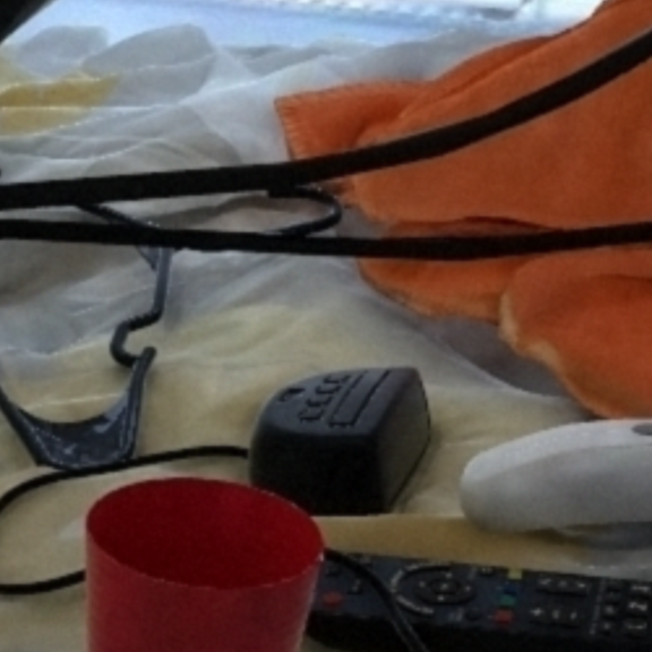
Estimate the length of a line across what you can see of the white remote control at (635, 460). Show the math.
True size ≈ 4.1 cm
Edges: (635, 420), (636, 521)
Size in the image = √((636 - 635)² + (521 - 420)²) = 101 px
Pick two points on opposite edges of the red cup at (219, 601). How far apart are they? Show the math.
True size ≈ 7.1 cm
Edges: (86, 601), (312, 601)
Size in the image = 312 - 86 = 226 px
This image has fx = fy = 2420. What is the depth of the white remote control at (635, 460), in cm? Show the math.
Depth = focal length × true size / size in the image = 2420 × 4.1 / 101 = 98.2 cm
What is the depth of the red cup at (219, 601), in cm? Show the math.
Depth = focal length × true size / size in the image = 2420 × 7.1 / 226 = 76.0 cm
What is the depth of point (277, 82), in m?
1.407
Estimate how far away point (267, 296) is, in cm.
121.1
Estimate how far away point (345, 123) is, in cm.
135.2
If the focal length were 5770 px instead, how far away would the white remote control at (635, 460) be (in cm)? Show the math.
Depth = focal length × true size / size in the image = 5770 × 4.1 / 101 = 234.2 cm
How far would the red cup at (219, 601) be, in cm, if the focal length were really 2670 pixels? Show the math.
Depth = focal length × true size / size in the image = 2670 × 7.1 / 226 = 83.9 cm
